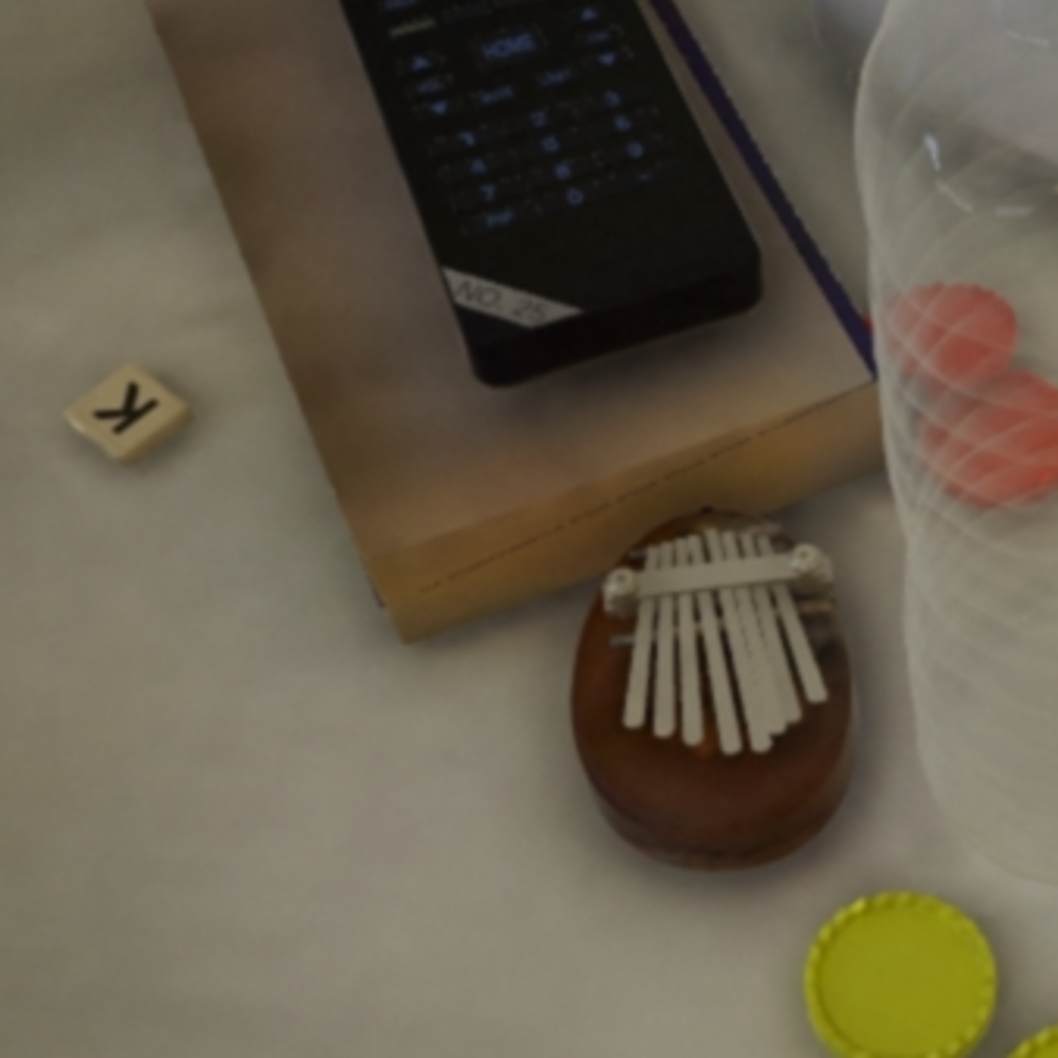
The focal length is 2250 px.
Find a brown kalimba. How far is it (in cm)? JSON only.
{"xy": [665, 687], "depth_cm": 38.2}
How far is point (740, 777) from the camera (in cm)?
37.9
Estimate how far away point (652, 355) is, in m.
0.422
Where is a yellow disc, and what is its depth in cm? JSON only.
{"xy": [915, 1012], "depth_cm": 36.7}
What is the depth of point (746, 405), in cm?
41.4
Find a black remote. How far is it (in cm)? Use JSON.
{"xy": [471, 1], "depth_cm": 44.7}
